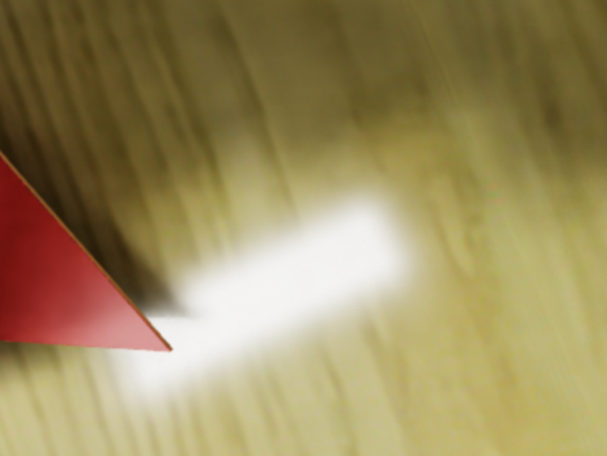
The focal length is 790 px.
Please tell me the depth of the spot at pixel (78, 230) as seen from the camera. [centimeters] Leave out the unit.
17.5
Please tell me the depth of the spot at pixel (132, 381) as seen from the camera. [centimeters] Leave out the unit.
17.5
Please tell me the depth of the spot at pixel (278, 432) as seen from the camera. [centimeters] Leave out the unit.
17.3
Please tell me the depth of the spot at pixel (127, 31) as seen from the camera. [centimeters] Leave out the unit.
17.3
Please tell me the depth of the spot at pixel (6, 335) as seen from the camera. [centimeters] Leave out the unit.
15.4
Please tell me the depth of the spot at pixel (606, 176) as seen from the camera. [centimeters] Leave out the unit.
16.6
